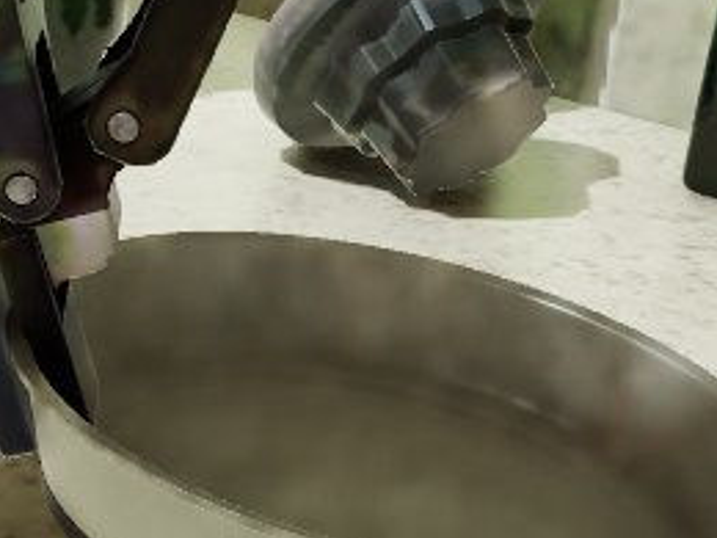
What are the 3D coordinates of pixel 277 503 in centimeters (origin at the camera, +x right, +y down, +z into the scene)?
(-1.4, 3.9, 33.4)

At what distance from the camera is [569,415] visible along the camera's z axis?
387 mm

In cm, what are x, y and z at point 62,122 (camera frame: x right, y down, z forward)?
(-4.6, -2.3, 31.0)

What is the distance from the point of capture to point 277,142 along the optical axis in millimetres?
598

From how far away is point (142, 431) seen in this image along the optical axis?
0.35 m

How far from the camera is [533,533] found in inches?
13.56

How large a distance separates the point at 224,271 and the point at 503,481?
0.07 m

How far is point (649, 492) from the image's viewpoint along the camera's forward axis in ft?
1.21

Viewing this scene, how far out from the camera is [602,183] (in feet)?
1.98

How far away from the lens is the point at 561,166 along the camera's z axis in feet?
2.02

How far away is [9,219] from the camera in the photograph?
30.9 centimetres

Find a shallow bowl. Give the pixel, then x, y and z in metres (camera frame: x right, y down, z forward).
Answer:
[539,509], at (0.032, 0.042, 0.354)
